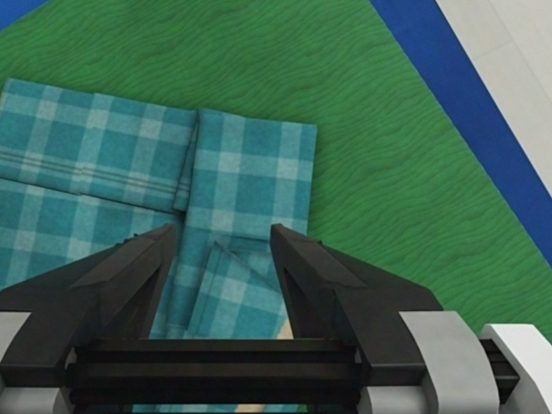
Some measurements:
left or right of the gripper, pixel (405, 2)? right
Quick one: in the hand's frame, is pixel (405, 2) up or down from the tool line, and how far? Give it in centimetres. up by 8.3 centimeters
sideways offset pixel (283, 205) vs gripper
Give it in centimetres. right by 3.8 centimeters
Does the TCP fall short of pixel (283, 205) after 10 centimeters along its heading? no
Pixel (405, 2): how far in front of the fingers, along the direction the hand points? Give it in centimetres. 26.1 centimeters
